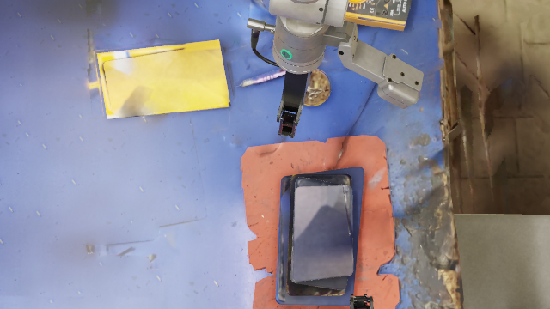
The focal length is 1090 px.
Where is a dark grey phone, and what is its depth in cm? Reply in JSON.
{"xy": [319, 209], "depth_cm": 142.6}
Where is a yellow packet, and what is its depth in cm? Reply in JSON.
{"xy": [187, 69], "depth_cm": 150.9}
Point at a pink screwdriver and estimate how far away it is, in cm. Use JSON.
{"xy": [265, 75], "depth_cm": 149.8}
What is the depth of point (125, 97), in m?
1.50
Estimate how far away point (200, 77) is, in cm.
150.6
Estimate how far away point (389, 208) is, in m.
1.47
